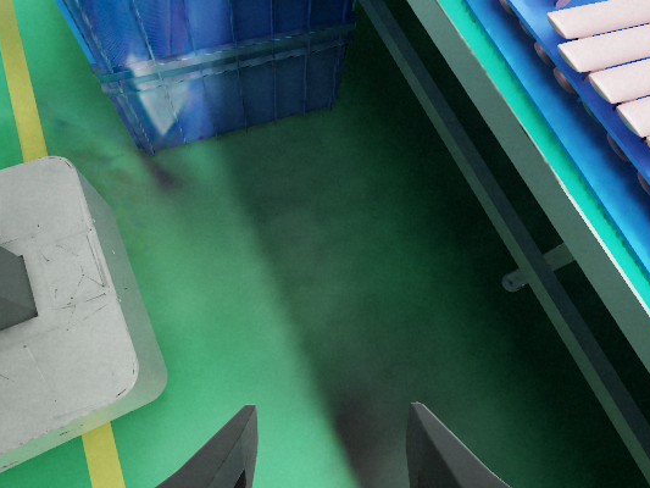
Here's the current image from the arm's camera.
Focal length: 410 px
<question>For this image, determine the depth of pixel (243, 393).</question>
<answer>918 mm</answer>
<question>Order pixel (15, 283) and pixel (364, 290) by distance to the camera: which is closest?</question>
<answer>pixel (15, 283)</answer>
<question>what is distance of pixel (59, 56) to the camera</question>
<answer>1206 mm</answer>
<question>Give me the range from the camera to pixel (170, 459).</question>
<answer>857 mm</answer>
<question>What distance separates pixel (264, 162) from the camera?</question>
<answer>1141 mm</answer>
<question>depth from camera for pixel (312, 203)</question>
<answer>1110 mm</answer>
